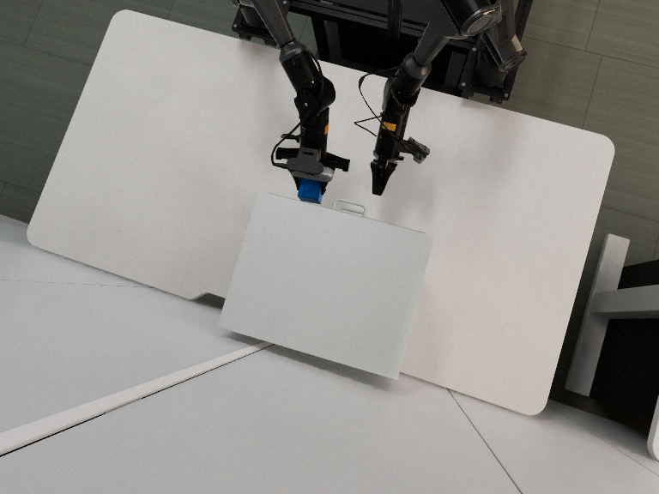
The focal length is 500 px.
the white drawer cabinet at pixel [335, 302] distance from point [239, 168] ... 56 centimetres
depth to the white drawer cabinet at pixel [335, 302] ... 91 centimetres
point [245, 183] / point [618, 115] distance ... 153 centimetres
